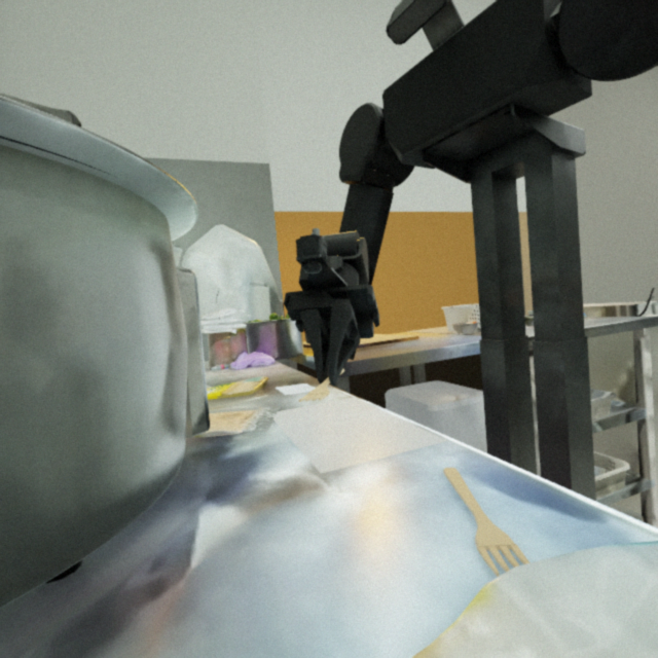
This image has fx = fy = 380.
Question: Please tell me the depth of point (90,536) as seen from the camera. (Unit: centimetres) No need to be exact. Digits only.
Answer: 21

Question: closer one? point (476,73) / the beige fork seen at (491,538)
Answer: beige fork seen at (491,538)

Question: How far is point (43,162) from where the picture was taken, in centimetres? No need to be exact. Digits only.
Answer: 20

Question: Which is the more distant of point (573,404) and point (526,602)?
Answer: point (573,404)

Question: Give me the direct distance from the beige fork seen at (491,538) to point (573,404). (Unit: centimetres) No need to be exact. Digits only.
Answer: 44

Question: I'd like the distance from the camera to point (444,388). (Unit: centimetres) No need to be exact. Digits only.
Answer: 134

